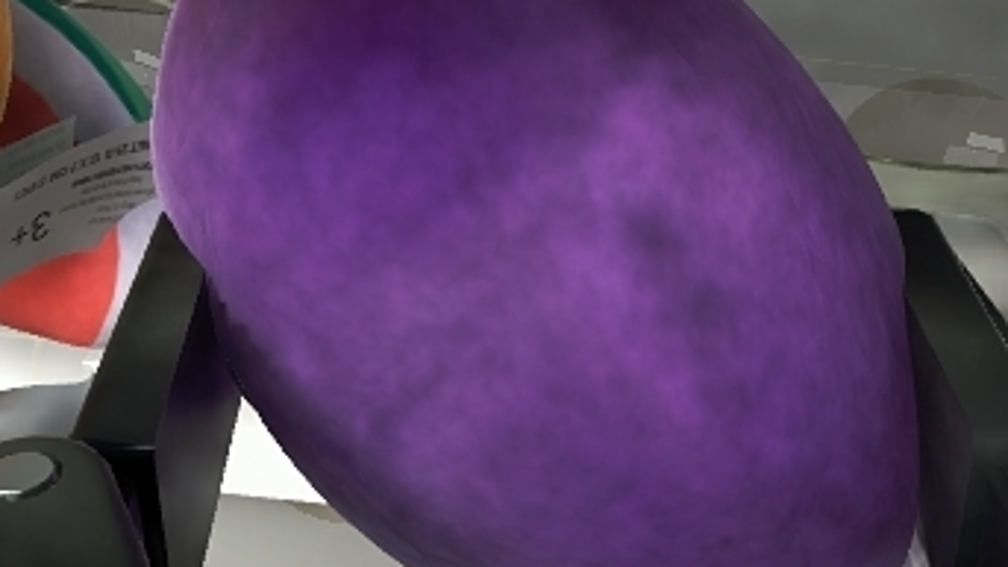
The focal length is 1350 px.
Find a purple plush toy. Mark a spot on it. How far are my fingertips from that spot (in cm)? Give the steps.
Where the fingertips would meet: at (541, 271), depth ≈ 14.0 cm
Purple plush toy: at (618, 257), depth ≈ 10.0 cm
Ahead = object depth - fingertip depth = 10.0 - 14.0 = -4.0 cm
Right of the fingertips ≈ 0.3 cm
Down from the fingertips ≈ -0.6 cm
Distance = sqrt(ahead^2 + right^2 + down^2) = sqrt((-4.0)^2 + 0.3^2 + (-0.6)^2) = 4.1 cm
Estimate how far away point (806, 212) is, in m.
0.11
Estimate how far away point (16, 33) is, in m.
0.20
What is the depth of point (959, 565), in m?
0.10
